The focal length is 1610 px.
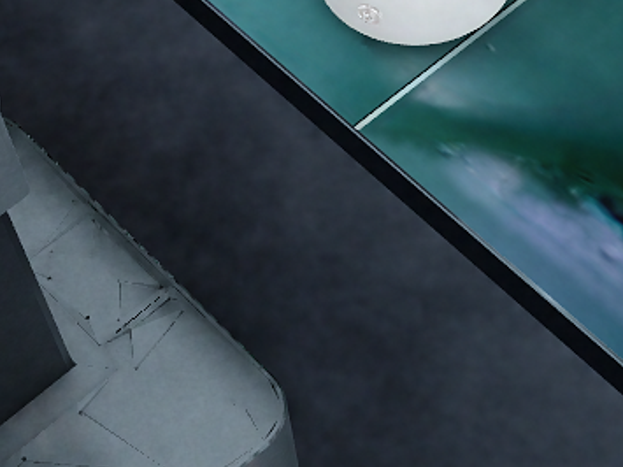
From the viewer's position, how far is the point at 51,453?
4.886 ft

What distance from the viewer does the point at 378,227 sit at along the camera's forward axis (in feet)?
6.145

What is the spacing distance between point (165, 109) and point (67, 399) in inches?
21.84

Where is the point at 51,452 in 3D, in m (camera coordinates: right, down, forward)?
(-0.237, 0.199, 1.490)

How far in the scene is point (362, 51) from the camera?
106.6 centimetres

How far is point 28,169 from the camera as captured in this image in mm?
1653

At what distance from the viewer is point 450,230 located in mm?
1015

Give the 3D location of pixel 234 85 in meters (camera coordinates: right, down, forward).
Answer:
(-0.096, -0.184, 1.992)

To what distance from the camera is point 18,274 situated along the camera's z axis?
4.483 feet

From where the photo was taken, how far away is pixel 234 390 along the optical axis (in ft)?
4.956

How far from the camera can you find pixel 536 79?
1.046 m

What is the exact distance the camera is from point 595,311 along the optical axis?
3.133ft

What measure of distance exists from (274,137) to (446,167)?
945 millimetres

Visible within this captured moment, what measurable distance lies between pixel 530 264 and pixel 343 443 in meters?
0.797

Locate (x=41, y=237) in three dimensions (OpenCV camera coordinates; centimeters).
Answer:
(-26.8, 0.4, 161.2)

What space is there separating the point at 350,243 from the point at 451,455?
28.8cm
